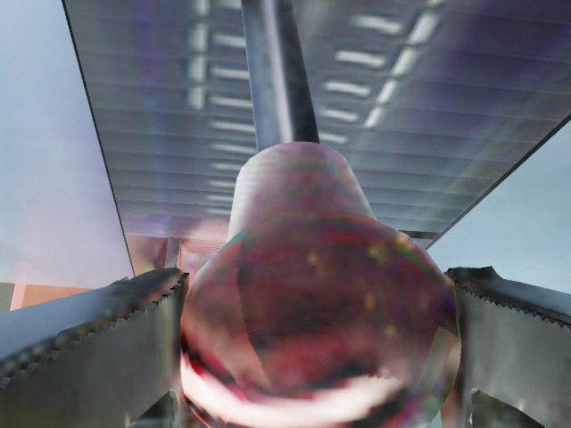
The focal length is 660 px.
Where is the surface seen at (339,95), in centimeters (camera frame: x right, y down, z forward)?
(2.3, -5.0, 28.0)

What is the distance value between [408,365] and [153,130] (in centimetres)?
27.0

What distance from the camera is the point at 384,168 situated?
0.346 m

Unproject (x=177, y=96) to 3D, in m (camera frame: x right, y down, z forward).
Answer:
(-0.046, -0.050, 0.282)

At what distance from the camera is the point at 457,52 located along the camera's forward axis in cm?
25.1

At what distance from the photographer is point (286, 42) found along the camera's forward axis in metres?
0.091

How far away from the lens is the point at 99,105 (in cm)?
29.0

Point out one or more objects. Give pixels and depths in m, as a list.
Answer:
- selector pin [252,325]: 0.054 m

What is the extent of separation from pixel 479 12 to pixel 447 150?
0.340 feet

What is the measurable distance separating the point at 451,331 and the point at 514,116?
25.9 centimetres

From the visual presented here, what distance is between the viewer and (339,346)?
2.09 inches

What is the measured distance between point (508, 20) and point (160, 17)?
123 millimetres

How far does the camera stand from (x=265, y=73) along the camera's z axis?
0.087m

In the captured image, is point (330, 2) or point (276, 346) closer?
point (276, 346)

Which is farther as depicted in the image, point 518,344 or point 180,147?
point 180,147

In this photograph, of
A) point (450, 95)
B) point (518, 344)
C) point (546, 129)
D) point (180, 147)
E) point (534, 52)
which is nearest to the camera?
point (518, 344)

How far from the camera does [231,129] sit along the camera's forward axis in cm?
30.8

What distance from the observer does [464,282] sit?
6.2 centimetres
